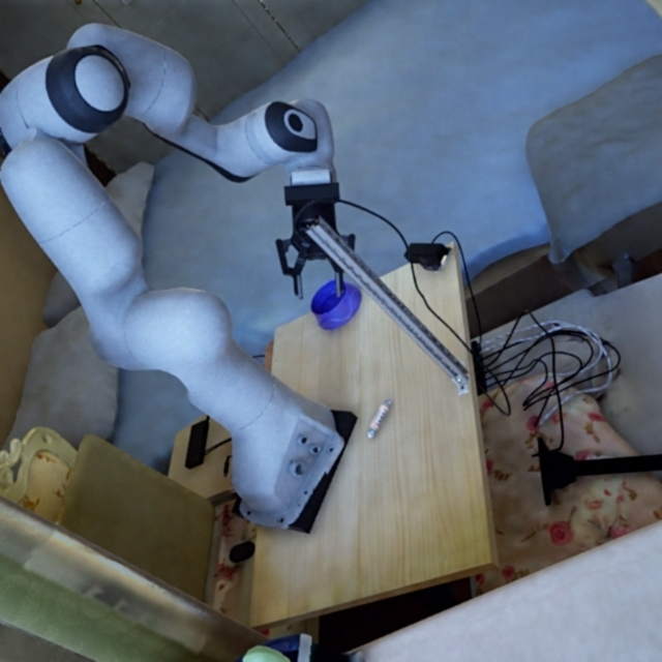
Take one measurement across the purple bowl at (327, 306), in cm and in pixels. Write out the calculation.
Real size ≈ 9.9 cm
Edges: (316, 322), (354, 284)
Size in the image = sqrt((354 - 316)^2 + (322 - 284)^2) = 54 px
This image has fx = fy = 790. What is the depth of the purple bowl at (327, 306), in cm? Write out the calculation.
Distance from the camera = focal length * real size / size in the image = 790 * 9.9 / 54 = 144.8 cm
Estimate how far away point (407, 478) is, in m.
1.160
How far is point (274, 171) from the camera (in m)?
2.564
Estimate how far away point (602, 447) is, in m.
1.267
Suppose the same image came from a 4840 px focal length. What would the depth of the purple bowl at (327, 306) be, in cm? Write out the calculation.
Distance from the camera = focal length * real size / size in the image = 4840 * 9.9 / 54 = 887.3 cm
